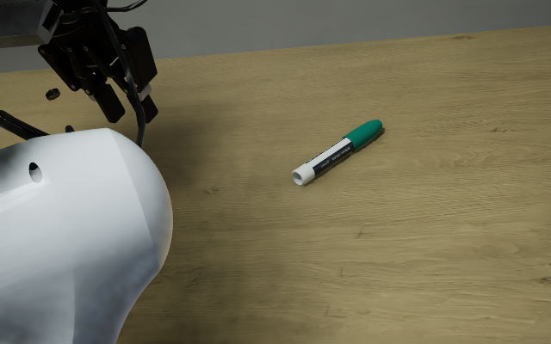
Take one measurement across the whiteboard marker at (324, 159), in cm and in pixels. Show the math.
Physical size ≈ 7.7 cm
Endpoints: (293, 181), (351, 142)
Size in pixels = √((351 − 293)² + (181 − 142)²) = 70 px
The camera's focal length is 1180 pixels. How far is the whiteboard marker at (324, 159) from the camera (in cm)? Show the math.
Depth = focal length × physical size ÷ size in pixels = 1180 × 7.7 ÷ 70 = 129.8 cm
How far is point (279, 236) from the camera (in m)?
1.149
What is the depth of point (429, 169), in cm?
119.7
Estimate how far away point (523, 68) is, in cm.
135.2
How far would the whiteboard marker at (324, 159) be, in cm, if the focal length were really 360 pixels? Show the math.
Depth = focal length × physical size ÷ size in pixels = 360 × 7.7 ÷ 70 = 39.6 cm
